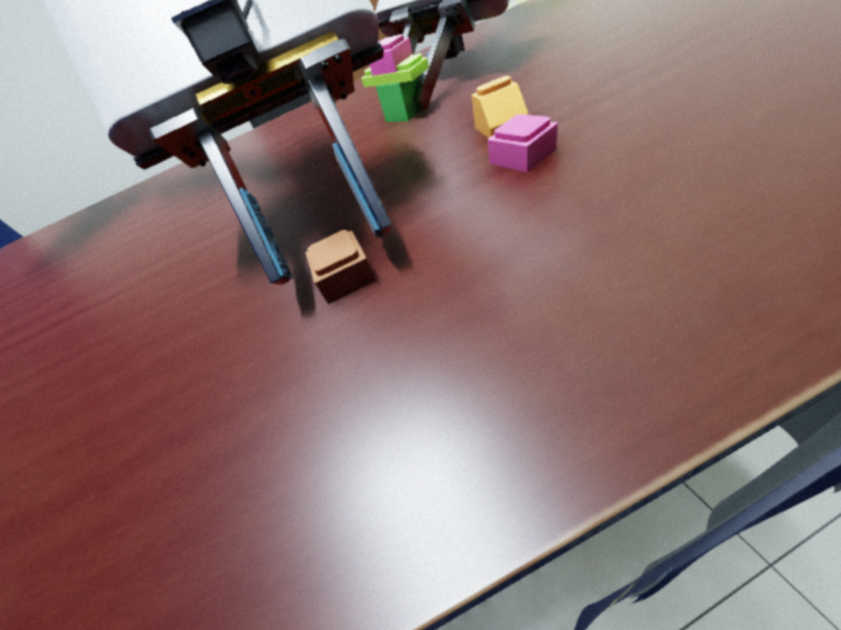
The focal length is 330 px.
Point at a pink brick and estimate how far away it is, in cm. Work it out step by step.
Pixel: (516, 147)
Edges: (488, 140), (556, 146)
Size in pixels = sqrt((556 - 488)^2 + (146 - 140)^2) = 68 px
Actual size ≈ 4.6 cm
Depth = focal length * actual size / size in pixels = 330 * 4.6 / 68 = 22.3 cm
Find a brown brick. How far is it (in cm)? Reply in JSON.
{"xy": [328, 266], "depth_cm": 18.2}
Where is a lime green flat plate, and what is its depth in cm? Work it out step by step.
Pixel: (405, 66)
Edges: (362, 82), (427, 63)
Size in pixels = sqrt((427 - 362)^2 + (82 - 63)^2) = 68 px
Actual size ≈ 7.0 cm
Depth = focal length * actual size / size in pixels = 330 * 7.0 / 68 = 34.0 cm
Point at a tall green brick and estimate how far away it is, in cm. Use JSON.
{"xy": [400, 94], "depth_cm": 33.7}
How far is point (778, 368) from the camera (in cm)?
10.8
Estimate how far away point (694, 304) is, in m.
0.130
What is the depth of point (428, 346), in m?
0.154
